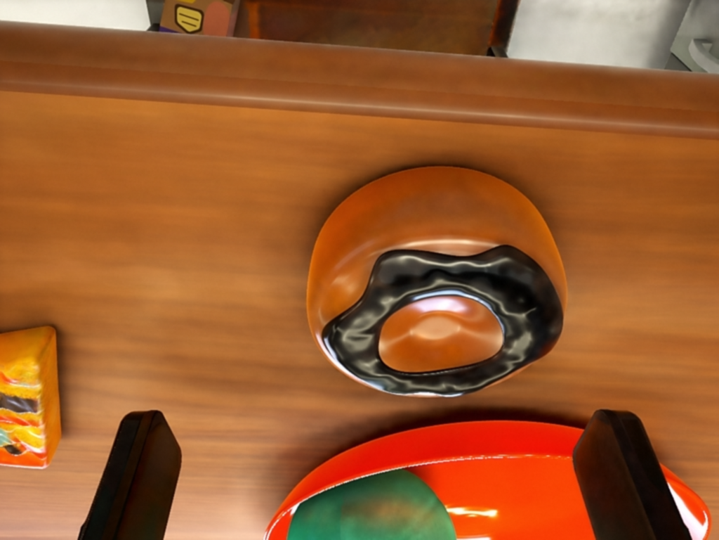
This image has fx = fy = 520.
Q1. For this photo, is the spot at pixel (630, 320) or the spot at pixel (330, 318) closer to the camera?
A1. the spot at pixel (330, 318)

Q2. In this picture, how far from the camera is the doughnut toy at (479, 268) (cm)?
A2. 10.0cm

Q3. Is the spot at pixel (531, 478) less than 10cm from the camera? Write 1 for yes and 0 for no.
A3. 0

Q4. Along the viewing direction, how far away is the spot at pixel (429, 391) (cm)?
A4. 12.8cm

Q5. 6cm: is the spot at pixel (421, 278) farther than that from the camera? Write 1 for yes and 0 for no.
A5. 1

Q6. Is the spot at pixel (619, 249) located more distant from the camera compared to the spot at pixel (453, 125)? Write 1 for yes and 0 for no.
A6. 1

